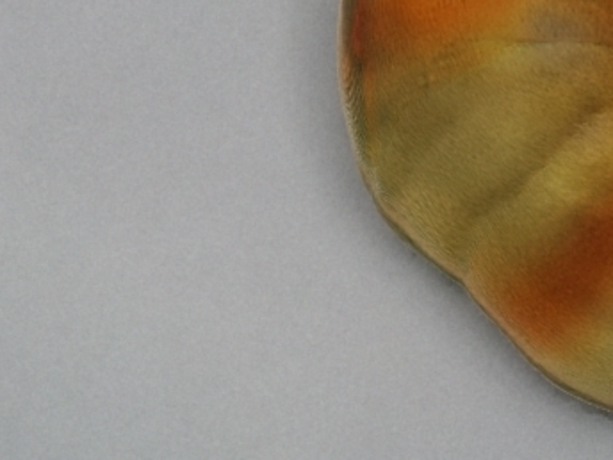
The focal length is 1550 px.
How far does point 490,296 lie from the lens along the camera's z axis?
235mm

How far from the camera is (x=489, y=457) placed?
9.67 inches

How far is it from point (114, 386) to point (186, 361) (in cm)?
1.2

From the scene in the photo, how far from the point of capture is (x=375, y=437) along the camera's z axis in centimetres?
24.6

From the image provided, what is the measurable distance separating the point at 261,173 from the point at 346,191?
0.01 meters

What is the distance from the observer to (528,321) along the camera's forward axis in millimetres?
229

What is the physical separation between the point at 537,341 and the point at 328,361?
36 millimetres

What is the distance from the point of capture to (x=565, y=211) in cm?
21.7

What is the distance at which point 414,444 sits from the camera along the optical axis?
0.25m

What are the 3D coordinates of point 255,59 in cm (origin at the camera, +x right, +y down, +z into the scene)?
(-0.9, -2.9, 26.2)

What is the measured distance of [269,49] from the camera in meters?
0.26

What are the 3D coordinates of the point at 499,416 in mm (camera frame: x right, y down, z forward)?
(31, 30, 247)

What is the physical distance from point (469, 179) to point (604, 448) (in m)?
0.05

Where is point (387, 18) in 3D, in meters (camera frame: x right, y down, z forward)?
(0.012, -0.030, 0.223)

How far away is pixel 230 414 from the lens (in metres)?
0.25

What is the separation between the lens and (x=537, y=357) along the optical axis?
0.779 ft
